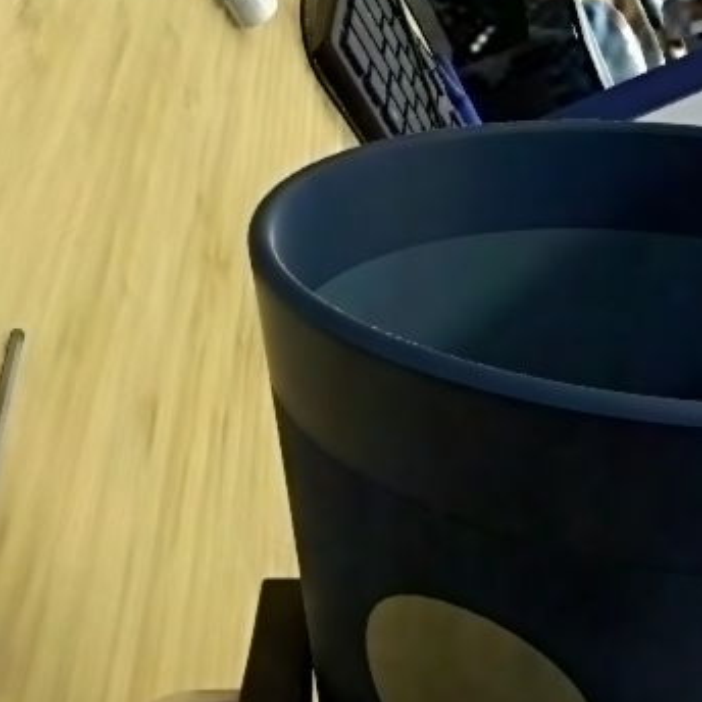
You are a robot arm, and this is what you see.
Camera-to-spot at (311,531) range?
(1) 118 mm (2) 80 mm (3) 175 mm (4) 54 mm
(1) 118 mm
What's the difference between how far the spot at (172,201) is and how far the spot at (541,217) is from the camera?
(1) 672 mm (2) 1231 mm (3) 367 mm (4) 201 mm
(4) 201 mm
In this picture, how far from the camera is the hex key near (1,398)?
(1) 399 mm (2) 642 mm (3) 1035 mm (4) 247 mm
(4) 247 mm
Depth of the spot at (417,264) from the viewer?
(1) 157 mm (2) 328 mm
(1) 157 mm
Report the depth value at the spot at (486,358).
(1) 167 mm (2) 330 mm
(1) 167 mm
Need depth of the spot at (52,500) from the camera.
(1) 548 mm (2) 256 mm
(2) 256 mm
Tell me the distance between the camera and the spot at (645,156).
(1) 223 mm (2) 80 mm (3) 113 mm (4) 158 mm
(4) 158 mm
